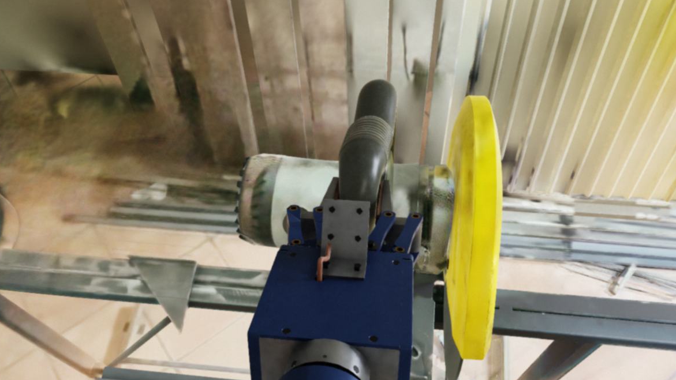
**what's the real distance the grey steel rail near 626,318 to the grey triangular metal plate near 173,277
Answer in inches. Leave out the unit.**
27.8

**Point 456,202 is how far from the camera in inches? Leave out the unit.**
22.4

**What's the camera-distance offset of point 564,200 beyond the grey triangular metal plate near 173,277 in inches? Leave out the unit.**
42.9

